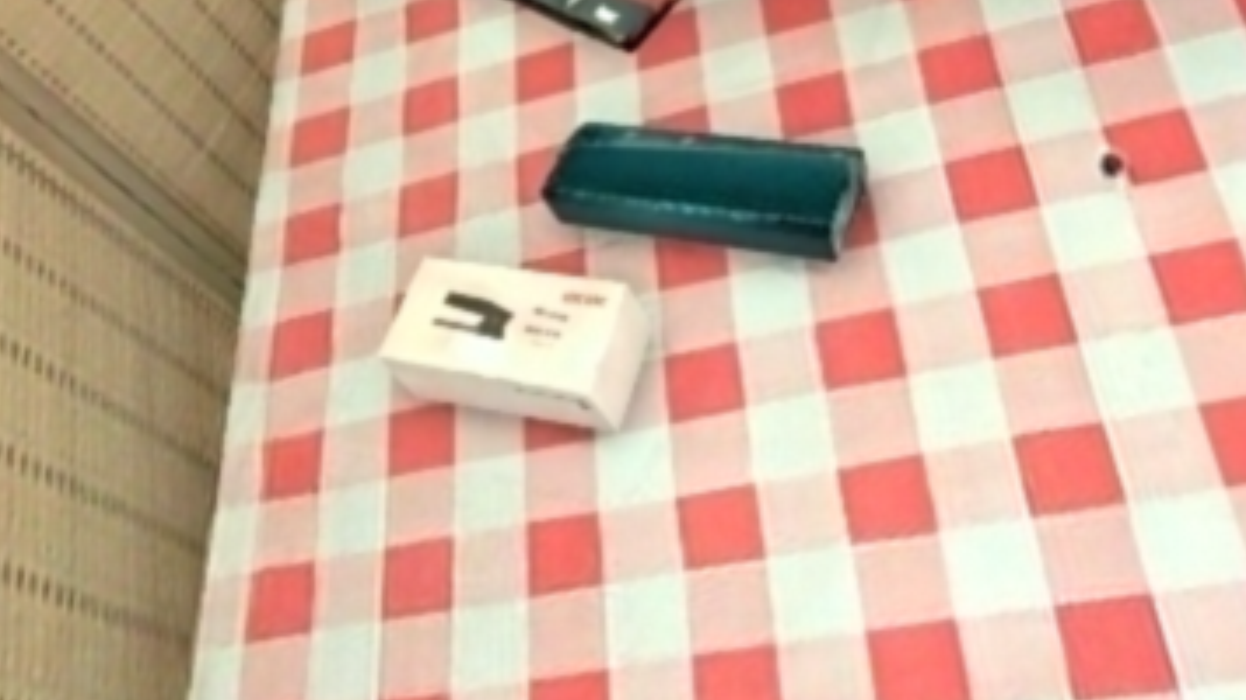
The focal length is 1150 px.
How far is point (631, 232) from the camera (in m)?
0.645
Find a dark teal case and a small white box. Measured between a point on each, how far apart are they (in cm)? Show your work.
Dark teal case: pixel (624, 187), depth ≈ 62.4 cm
Small white box: pixel (435, 337), depth ≈ 60.1 cm
Difference across the image ≈ 12.8 cm
Depth difference = 62.4 - 60.1 = 2.3 cm
Distance = sqrt(difference across the image^2 + depth difference^2) = sqrt(12.8^2 + 2.3^2) = 13.0 cm
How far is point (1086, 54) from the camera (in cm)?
61.3
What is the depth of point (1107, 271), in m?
0.553
